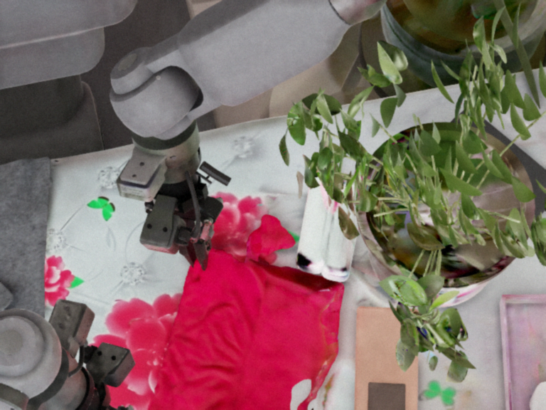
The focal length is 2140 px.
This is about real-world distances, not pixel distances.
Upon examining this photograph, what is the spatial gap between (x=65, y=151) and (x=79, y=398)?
922 millimetres

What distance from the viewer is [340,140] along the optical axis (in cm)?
240.5

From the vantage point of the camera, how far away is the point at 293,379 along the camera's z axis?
8.547ft

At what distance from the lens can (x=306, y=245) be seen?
264.0 cm

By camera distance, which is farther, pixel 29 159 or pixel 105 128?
pixel 105 128

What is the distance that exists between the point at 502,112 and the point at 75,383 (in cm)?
55.0

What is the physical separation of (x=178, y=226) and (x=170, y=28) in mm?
951

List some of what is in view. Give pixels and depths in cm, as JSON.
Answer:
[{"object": "leafy plant", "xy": [436, 252], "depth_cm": 254.3}, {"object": "red garment", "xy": [256, 320], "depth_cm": 261.7}]

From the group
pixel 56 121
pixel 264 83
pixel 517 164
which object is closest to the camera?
pixel 264 83

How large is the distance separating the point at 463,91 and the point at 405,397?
1.334 ft

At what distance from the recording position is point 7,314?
224.4 centimetres

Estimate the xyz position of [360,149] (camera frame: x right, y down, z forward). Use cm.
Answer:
(9.8, -6.2, 239.0)

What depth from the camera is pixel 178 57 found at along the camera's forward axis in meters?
2.31

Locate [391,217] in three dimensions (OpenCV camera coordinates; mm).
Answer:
(136, 14, 2457)

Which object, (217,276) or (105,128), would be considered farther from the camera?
(105,128)

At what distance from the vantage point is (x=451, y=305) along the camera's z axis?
2.64m

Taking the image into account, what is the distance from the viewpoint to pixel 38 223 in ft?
8.73

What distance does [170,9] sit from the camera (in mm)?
3367
